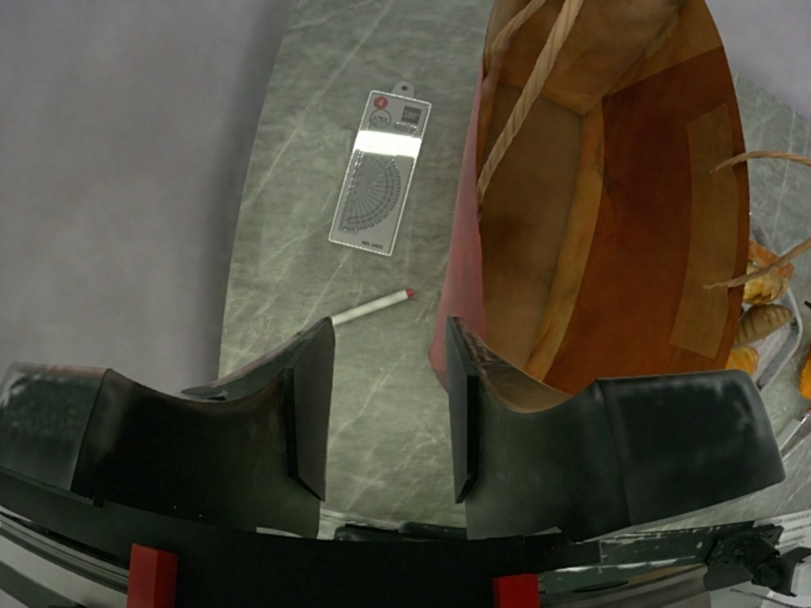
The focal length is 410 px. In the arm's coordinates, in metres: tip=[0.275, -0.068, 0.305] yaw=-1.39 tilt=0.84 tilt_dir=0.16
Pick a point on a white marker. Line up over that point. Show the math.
White marker: pixel (392, 298)
Where the gripper would land: (399, 281)
Gap right in the picture ≈ -0.008 m
Gap up in the picture ≈ -0.018 m
Picture right, in the arm's axes = (cos(yaw), sin(yaw)) = (cos(-1.39), sin(-1.39)) = (0.180, -0.984)
Picture up, in the arm's axes = (-sin(yaw), cos(yaw)) = (0.984, 0.180)
Move = gap right × picture right + gap up × picture up = -0.008 × (0.180, -0.984) + (-0.018) × (0.984, 0.180) = (-0.019, 0.005) m
Target = tip + move = (0.275, -0.068) + (-0.019, 0.005) = (0.256, -0.063) m
Distance to move = √((-0.019)² + 0.005²) = 0.01965 m
Already lined up (within 0.02 m)? 0.01965 < 0.02, so yes
